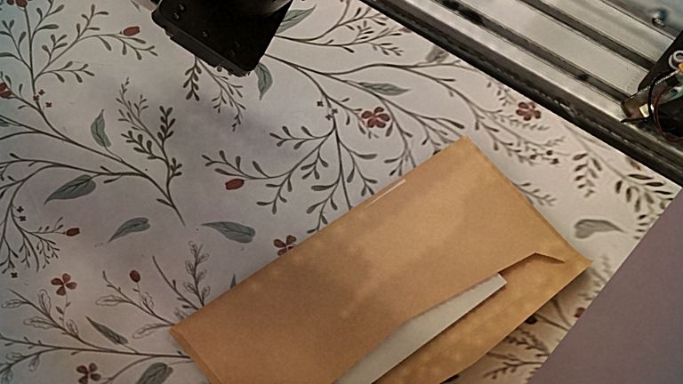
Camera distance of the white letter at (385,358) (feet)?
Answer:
5.0 feet.
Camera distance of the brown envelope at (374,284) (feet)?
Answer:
5.1 feet.
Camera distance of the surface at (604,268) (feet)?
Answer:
5.1 feet.
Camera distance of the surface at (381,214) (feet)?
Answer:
5.2 feet.
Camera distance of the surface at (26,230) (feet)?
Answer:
5.2 feet.
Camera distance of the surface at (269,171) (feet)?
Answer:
5.2 feet.
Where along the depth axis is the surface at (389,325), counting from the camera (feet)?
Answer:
5.0 feet.
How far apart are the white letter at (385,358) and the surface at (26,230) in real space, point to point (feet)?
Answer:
0.8 feet.
